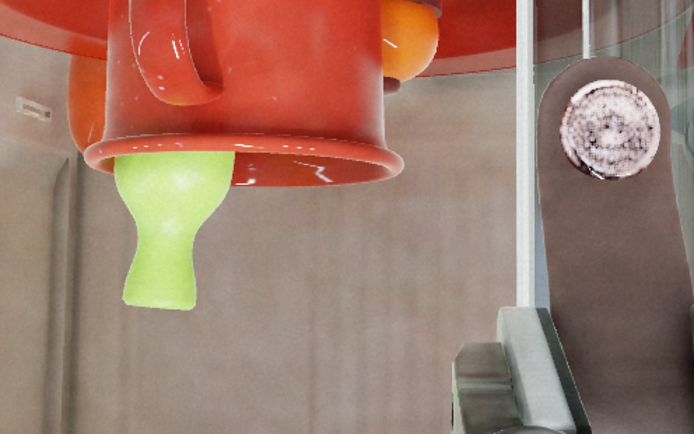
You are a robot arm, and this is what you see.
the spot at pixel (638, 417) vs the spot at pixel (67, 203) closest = spot at pixel (638, 417)
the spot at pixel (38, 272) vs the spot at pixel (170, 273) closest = spot at pixel (170, 273)
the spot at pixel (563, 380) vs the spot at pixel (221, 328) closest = spot at pixel (563, 380)
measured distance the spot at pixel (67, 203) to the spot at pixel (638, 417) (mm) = 431
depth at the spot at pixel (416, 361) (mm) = 520
